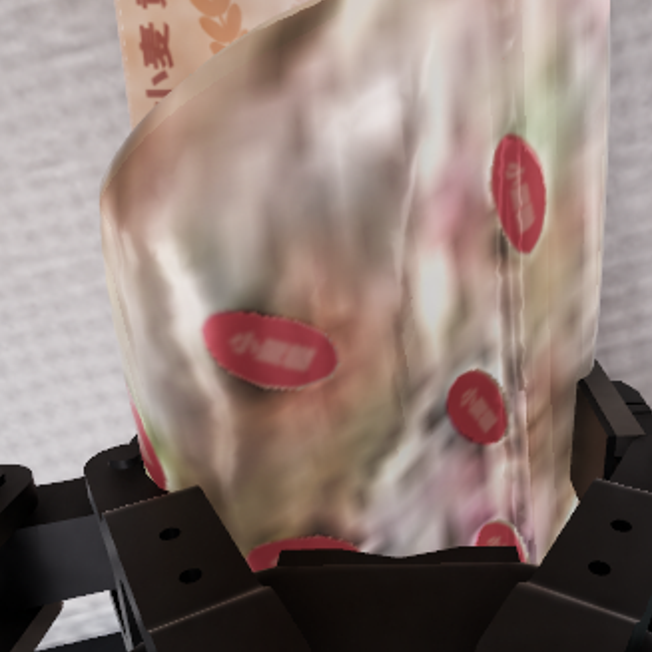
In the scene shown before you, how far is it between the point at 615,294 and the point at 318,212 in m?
0.14

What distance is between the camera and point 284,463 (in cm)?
10.4

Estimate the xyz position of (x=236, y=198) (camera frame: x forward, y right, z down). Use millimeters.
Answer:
(96, -11, -16)

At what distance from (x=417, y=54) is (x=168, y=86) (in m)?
0.07

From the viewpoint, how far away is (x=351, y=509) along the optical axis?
0.11 m

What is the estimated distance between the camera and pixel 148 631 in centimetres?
7.2

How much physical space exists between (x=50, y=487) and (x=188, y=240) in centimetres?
5.1

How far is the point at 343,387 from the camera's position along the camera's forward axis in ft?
0.34

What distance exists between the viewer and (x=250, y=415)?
0.327 ft

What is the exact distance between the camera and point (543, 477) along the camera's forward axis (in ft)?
0.44

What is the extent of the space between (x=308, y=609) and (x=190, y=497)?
0.02 metres

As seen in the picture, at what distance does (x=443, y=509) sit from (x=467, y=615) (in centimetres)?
4.7

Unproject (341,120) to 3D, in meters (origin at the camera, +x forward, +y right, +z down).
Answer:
(0.097, 0.003, -0.027)

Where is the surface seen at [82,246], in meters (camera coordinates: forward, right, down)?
(0.213, -0.067, -0.022)

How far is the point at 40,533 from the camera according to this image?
11.0cm

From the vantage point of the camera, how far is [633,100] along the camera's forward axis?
0.607 ft

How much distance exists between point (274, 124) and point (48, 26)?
0.12 meters

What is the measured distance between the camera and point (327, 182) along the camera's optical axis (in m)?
0.10
